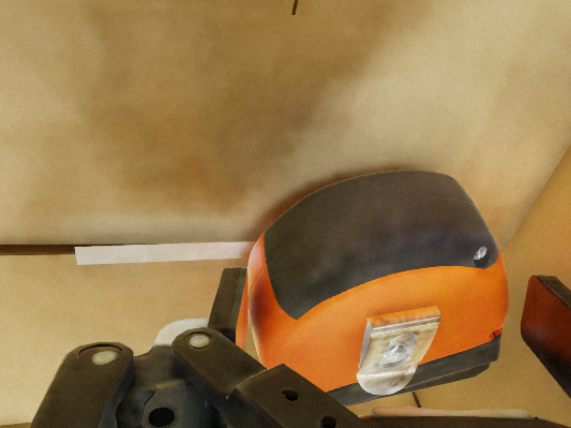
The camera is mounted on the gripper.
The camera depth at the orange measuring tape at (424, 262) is 131 mm.
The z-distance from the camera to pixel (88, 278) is 168 mm.
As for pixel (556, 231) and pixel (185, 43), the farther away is pixel (556, 231).
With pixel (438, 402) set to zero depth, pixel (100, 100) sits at -107 mm.
